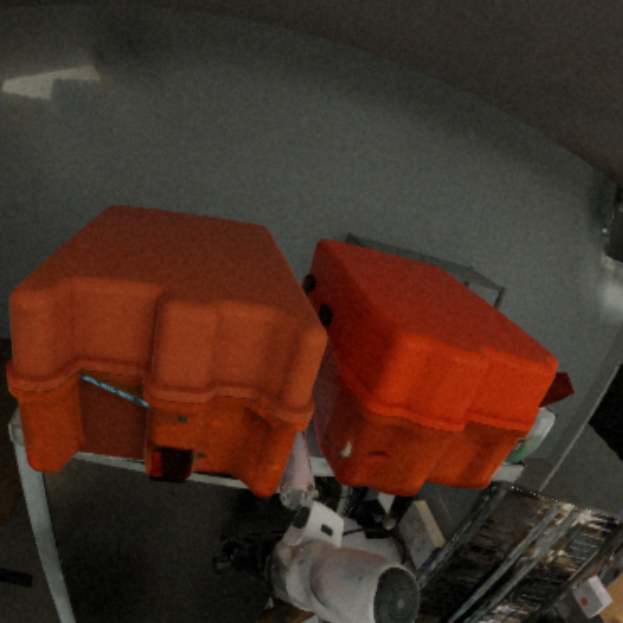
[request] Does the orange case at (152, 298) sit beyond the 10 in mark from the camera?
[reply] yep
[request] What distance separates pixel (85, 383) from the orange case at (152, 298), in inches?
[reply] I get 5.3 in.
[request] In terms of distance to the camera, which is greater: pixel (133, 234) or pixel (17, 357)?
[reply] Pixel (133, 234) sits farther back.
[request] Please report the distance between the lens and pixel (44, 268). [inches]
[reply] Roughly 15.6 in.
[request] Determine whether pixel (90, 423) is positioned at a distance of less than 30 in from the camera.
[reply] yep
[request] If you measured straight from pixel (17, 357) to pixel (485, 426) with a ruler, what would you get, in inches?
[reply] 23.6 in
[request] I'd like the distance from the camera to pixel (485, 426). [inches]
[reply] About 22.2 in.
